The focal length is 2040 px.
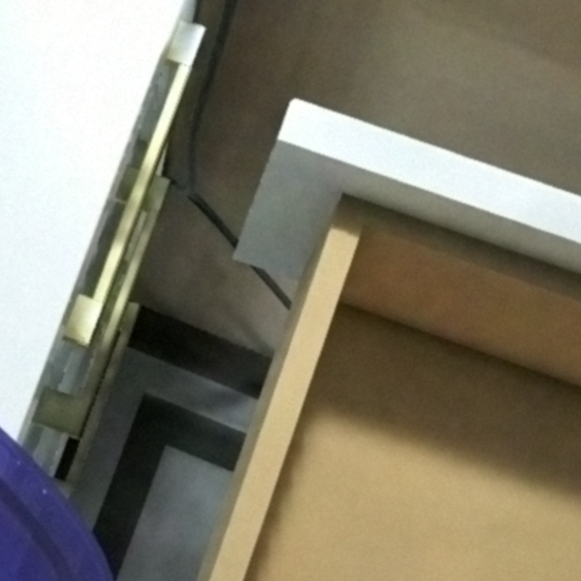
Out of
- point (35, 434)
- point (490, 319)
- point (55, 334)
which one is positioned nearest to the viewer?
point (55, 334)

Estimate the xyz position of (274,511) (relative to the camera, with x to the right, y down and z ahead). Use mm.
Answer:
(-7, 97, 894)

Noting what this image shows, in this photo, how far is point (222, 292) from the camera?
5.480 ft

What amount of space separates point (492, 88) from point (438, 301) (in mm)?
894

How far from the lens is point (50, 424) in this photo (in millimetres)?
1069

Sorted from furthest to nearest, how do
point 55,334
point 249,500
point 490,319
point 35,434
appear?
point 35,434 > point 490,319 > point 249,500 > point 55,334

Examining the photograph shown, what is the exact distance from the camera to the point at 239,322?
166.6cm

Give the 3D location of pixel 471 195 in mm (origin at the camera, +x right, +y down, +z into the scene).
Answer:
(69, -36, 779)

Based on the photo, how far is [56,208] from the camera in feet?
2.291

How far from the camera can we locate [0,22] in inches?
28.04

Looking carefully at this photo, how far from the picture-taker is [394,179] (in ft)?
2.550

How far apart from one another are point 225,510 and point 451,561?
0.112 metres

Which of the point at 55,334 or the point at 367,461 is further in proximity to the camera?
the point at 367,461

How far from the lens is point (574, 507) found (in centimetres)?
91.1

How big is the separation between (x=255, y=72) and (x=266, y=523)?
0.876m

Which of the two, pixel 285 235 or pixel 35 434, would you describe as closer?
pixel 285 235

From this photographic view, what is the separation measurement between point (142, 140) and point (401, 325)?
0.983 feet

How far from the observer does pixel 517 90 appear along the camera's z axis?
1745mm

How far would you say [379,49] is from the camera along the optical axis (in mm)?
1739

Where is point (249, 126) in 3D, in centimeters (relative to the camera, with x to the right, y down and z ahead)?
(-3.4, -13.7, 170.8)

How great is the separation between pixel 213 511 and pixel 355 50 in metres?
0.413

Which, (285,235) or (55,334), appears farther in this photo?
(285,235)

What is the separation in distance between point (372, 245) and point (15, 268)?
188mm
